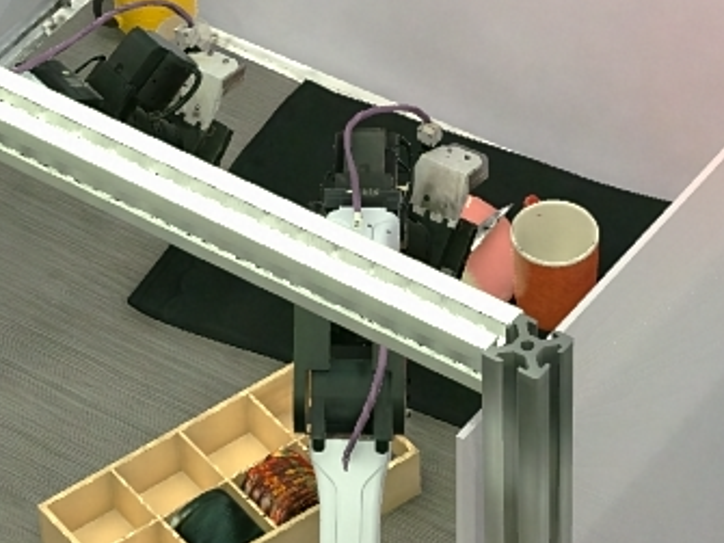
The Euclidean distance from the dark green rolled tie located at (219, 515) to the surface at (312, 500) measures 0.08 meters.
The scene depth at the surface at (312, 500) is 3.39 meters.
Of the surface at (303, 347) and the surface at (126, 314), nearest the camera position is the surface at (303, 347).
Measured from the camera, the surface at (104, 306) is 3.66 meters away.
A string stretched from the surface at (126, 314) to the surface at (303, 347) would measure 0.58 meters.
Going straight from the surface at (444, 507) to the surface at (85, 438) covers 0.34 meters.
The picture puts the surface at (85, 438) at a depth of 3.54 meters.
